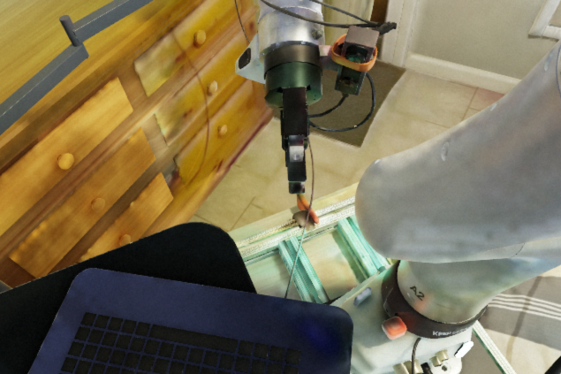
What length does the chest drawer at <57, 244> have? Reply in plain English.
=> close to 50.3 centimetres
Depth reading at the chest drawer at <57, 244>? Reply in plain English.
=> The depth is 117.1 centimetres.
